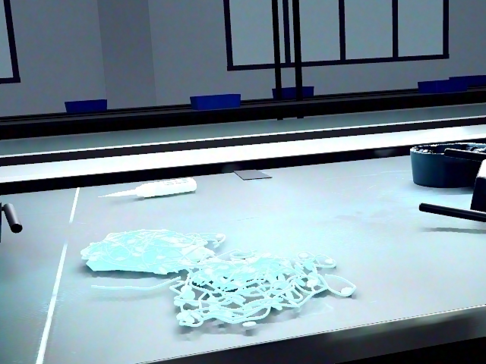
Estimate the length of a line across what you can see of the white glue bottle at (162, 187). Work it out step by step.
True size ≈ 10.5 cm
Edge pixels: (138, 191), (195, 183)
Apparent size = √((195 − 138)² + (191 − 183)²) = 58 px
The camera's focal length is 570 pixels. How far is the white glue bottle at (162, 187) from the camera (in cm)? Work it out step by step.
Distance from the camera = focal length × true size / apparent size = 570 × 10.5 / 58 = 103.2 cm
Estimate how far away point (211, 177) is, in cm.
119.0
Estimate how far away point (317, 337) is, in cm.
44.9
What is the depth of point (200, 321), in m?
0.47
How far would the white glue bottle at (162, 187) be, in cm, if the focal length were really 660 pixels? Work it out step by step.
Distance from the camera = focal length × true size / apparent size = 660 × 10.5 / 58 = 119.5 cm
